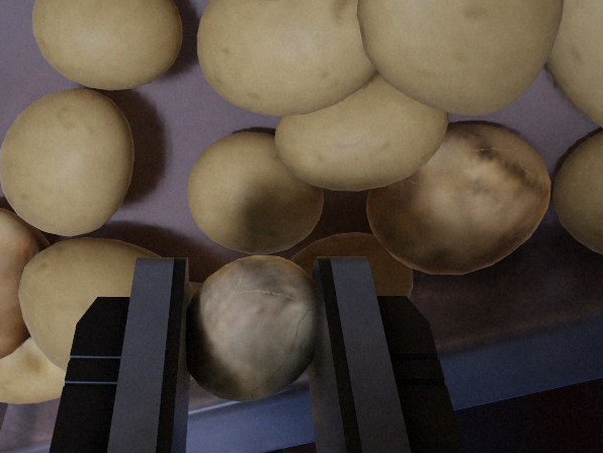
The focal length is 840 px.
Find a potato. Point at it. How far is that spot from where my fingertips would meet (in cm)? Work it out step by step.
Where the fingertips would meet: pixel (250, 341), depth: about 11.4 cm
Potato: pixel (267, 322), depth: about 10.5 cm
Ahead = object depth - fingertip depth = 10.5 - 11.4 = -0.9 cm
Right of the fingertips: about 0.2 cm
Down from the fingertips: about -0.3 cm
Straight-line distance = sqrt(ahead^2 + right^2 + down^2) = sqrt((-0.9)^2 + 0.2^2 + (-0.3)^2) = 1.0 cm
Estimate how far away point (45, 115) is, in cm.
17.5
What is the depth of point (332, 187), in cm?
18.5
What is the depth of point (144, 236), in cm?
23.0
